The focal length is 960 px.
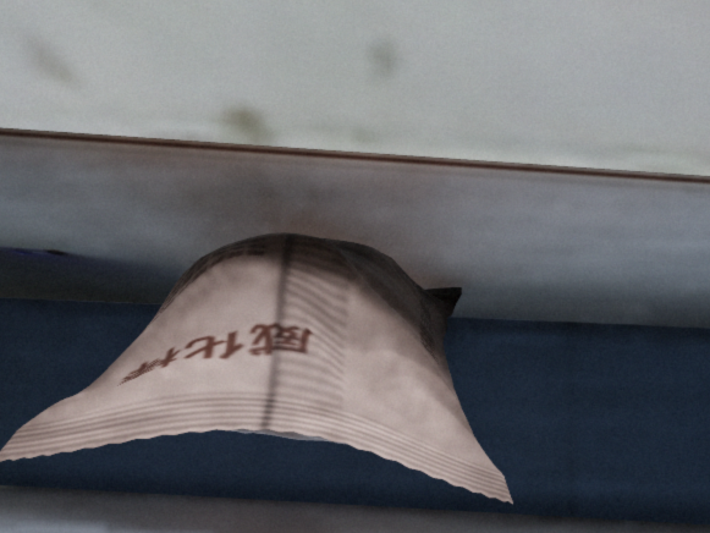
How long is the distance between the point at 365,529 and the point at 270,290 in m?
0.09

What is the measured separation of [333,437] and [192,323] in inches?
1.19

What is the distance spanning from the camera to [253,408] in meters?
0.12

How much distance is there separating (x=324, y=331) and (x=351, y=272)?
1.5cm

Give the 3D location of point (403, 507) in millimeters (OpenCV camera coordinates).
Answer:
(12, 59, 240)

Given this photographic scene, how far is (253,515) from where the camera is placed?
0.21 meters

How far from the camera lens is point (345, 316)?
0.14 m

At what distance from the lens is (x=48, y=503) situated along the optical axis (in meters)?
0.21

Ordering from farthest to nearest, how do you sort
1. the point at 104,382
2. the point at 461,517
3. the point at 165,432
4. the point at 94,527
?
the point at 461,517, the point at 94,527, the point at 104,382, the point at 165,432

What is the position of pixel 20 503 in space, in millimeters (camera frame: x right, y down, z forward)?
(-72, 51, 209)

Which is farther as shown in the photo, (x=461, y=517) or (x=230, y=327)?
(x=461, y=517)

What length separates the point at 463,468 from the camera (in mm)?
117

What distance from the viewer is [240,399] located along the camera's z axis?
11.7 cm

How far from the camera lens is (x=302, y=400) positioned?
0.390 feet

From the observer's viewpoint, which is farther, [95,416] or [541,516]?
[541,516]

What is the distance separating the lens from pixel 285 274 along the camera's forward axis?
13.6 cm

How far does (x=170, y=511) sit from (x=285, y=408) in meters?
0.10
